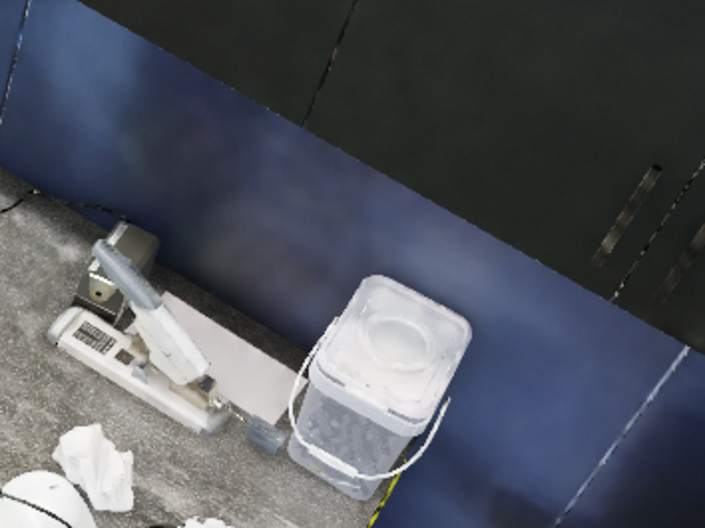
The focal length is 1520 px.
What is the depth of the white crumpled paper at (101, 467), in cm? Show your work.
Actual size ≈ 13.8 cm
Opposite edges: (69, 432), (133, 501)
Size in pixels = sqrt((133 - 69)^2 + (501 - 432)^2) = 94 px
Distance = focal length * actual size / size in pixels = 1520 * 13.8 / 94 = 223.1 cm
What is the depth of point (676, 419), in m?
2.257
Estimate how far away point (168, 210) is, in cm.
255.9
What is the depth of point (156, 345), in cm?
235.6
